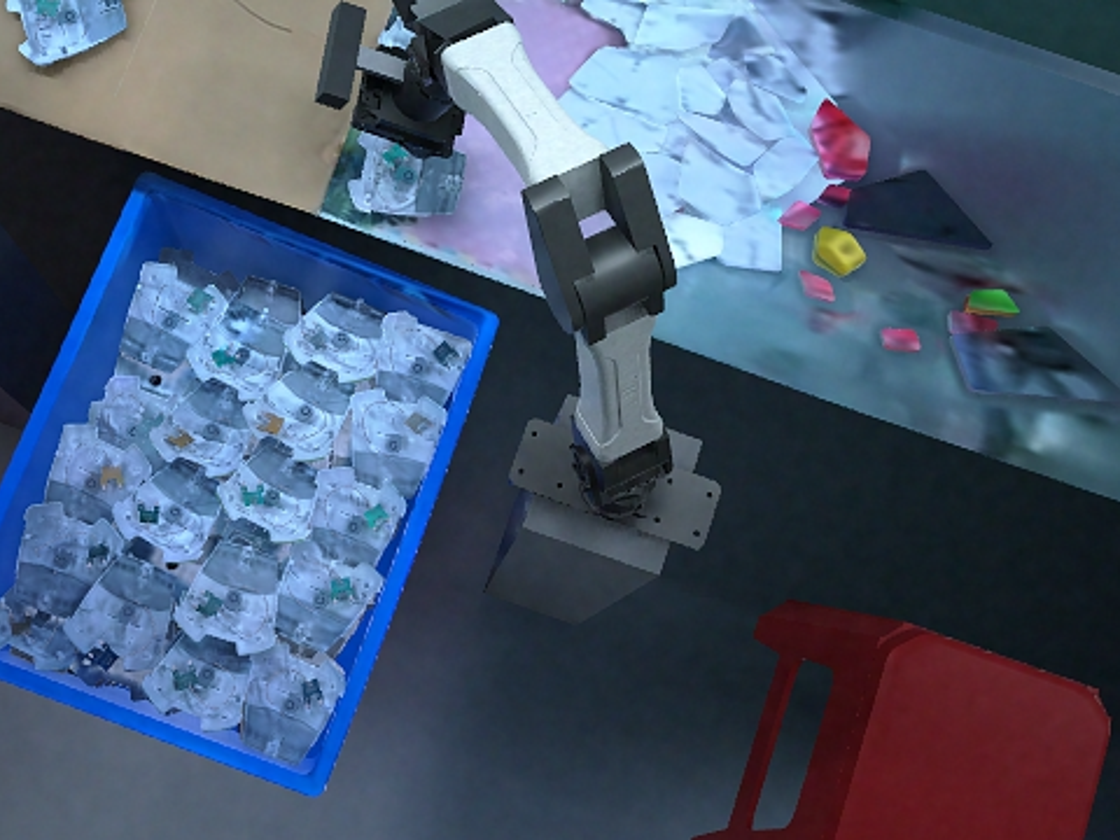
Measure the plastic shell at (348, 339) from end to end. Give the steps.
True size ≈ 9.2 cm
Endpoints: (301, 319), (380, 353)
Size in the image = √((380 − 301)² + (353 − 319)²) = 86 px
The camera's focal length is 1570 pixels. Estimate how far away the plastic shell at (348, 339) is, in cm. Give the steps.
Depth = focal length × true size ÷ size in the image = 1570 × 9.2 ÷ 86 = 168.0 cm
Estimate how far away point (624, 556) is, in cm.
151.8
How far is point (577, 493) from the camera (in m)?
1.52
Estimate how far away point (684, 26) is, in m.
1.60
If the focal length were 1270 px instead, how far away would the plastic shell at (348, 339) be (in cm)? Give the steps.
Depth = focal length × true size ÷ size in the image = 1270 × 9.2 ÷ 86 = 135.9 cm
